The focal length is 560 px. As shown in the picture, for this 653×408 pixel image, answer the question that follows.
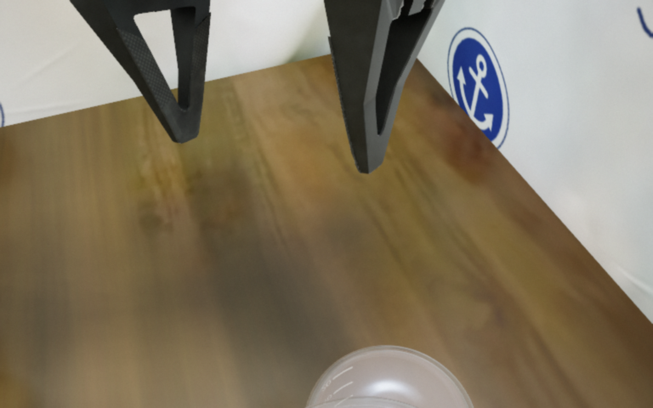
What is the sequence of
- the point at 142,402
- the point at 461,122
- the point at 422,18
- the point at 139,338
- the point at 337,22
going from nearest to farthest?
the point at 337,22
the point at 422,18
the point at 142,402
the point at 139,338
the point at 461,122

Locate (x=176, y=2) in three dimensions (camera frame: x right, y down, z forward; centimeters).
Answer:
(-6.7, -9.0, 24.9)

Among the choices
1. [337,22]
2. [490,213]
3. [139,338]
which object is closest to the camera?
[337,22]

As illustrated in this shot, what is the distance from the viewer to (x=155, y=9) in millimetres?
240

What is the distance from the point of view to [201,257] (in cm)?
45.0

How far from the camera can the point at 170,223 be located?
477mm

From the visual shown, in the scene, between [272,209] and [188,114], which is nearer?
[188,114]

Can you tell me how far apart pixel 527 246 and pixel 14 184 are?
18.06 inches

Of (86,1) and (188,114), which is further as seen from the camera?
(188,114)

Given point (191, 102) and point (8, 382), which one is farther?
point (8, 382)

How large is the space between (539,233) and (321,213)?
0.592 ft

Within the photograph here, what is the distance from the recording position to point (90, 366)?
387 millimetres

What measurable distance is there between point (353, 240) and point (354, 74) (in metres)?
0.283

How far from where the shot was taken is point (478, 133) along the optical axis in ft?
1.796

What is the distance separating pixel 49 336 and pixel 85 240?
0.294ft

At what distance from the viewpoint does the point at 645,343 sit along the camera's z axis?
38.7 centimetres

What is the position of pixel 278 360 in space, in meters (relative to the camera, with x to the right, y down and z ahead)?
(-0.033, 0.108, 0.386)

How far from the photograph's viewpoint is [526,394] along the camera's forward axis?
364mm

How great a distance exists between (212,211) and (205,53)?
0.235 m

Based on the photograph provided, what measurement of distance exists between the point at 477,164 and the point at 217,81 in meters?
0.299

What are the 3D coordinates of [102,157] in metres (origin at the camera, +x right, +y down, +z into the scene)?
(-0.216, -0.045, 0.539)

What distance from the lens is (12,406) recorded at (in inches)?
14.52

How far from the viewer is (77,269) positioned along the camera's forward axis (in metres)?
0.446
